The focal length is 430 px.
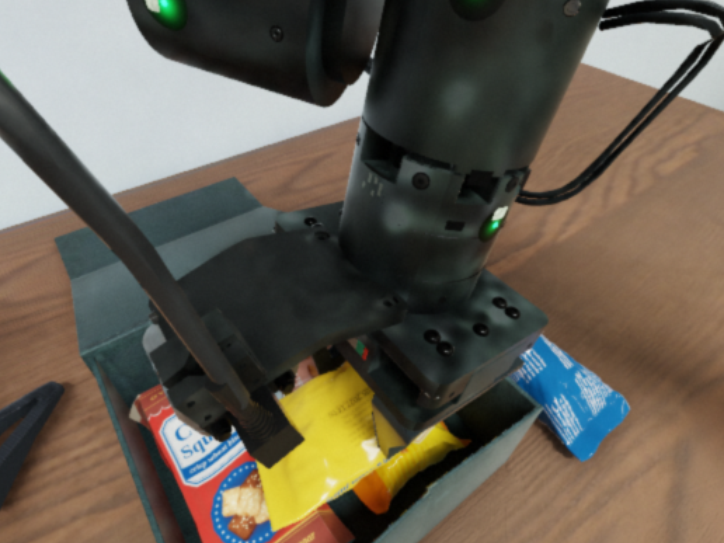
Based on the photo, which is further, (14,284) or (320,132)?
(320,132)

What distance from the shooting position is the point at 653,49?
1212mm

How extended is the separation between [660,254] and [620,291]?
8.3cm

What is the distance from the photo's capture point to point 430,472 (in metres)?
0.290

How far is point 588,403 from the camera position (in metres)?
0.310

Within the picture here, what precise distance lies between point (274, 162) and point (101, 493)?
404 mm

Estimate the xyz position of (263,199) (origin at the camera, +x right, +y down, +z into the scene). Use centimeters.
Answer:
(-11.5, -8.3, 49.7)

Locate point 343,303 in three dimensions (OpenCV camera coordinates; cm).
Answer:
(-0.6, 1.0, 13.7)

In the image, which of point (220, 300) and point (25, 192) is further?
point (25, 192)

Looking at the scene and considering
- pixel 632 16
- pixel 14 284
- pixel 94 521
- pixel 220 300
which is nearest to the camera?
pixel 632 16

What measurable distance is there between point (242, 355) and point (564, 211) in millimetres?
491

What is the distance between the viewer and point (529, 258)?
1.464 ft

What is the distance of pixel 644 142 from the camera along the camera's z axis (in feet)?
2.075

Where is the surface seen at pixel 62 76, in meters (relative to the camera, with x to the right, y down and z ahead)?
(-0.298, -0.194, 0.419)

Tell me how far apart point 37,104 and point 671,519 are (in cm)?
62.3

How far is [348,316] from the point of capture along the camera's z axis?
0.438ft

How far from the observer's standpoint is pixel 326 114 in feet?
2.131

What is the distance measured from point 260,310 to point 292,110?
21.07 inches

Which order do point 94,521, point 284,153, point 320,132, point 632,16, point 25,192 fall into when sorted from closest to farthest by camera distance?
1. point 632,16
2. point 94,521
3. point 25,192
4. point 284,153
5. point 320,132

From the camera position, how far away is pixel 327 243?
16.2 centimetres

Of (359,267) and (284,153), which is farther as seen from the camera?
(284,153)

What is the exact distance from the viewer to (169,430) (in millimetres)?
249

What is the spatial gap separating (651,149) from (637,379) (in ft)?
1.352
